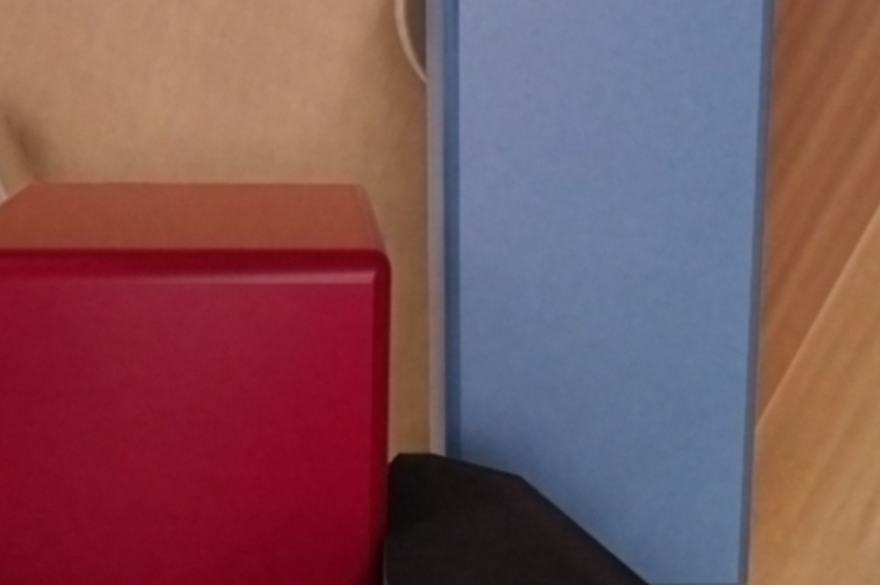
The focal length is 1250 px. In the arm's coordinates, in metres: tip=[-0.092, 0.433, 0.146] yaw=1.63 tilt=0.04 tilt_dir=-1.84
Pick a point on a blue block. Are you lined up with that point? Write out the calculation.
Blue block: pixel (595, 372)
Spot straight below the gripper: (259, 352)
Gap right in the picture ≈ 0.035 m
Gap up in the picture ≈ 0.014 m
Picture right, in the arm's axes = (cos(yaw), sin(yaw)) = (cos(1.63), sin(1.63)) = (-0.059, 0.998)
Picture up, in the arm's axes = (-sin(yaw), cos(yaw)) = (-0.998, -0.059)
Move = gap right × picture right + gap up × picture up = 0.035 × (-0.059, 0.998) + 0.014 × (-0.998, -0.059) = (-0.016, 0.034) m
New position = tip + move = (-0.092, 0.433) + (-0.016, 0.034) = (-0.108, 0.467) m
Distance to move = √((-0.016)² + 0.034²) = 0.038 m
Lined up (within 0.02 m)? 0.038 ≥ 0.02, so no
